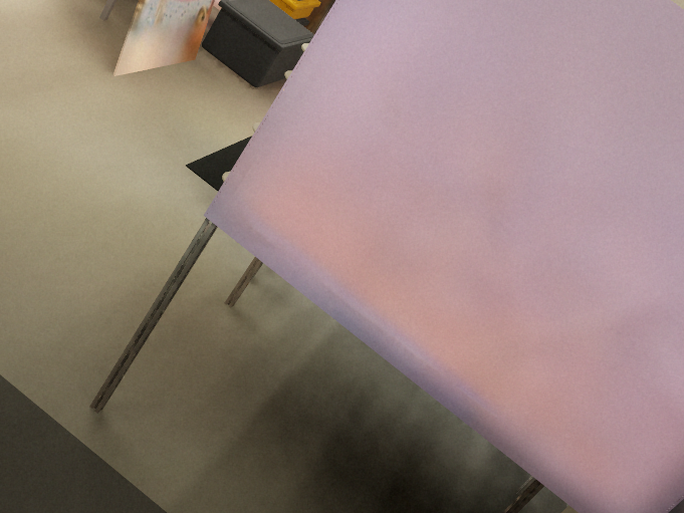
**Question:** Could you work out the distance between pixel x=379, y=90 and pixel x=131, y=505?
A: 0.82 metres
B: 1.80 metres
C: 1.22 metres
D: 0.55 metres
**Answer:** C: 1.22 metres

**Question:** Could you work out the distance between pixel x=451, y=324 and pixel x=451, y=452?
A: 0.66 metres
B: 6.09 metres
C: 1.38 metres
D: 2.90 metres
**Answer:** C: 1.38 metres

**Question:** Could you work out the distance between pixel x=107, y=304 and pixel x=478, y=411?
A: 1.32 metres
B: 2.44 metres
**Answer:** A: 1.32 metres

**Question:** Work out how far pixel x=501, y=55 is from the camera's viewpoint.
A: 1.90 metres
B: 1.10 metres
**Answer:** A: 1.90 metres

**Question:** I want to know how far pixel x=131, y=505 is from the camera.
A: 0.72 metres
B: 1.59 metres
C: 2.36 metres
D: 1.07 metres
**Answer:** C: 2.36 metres

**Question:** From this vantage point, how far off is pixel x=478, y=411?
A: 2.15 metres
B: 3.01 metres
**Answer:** A: 2.15 metres

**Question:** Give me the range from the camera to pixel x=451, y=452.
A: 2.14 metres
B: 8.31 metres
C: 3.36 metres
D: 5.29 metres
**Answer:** C: 3.36 metres

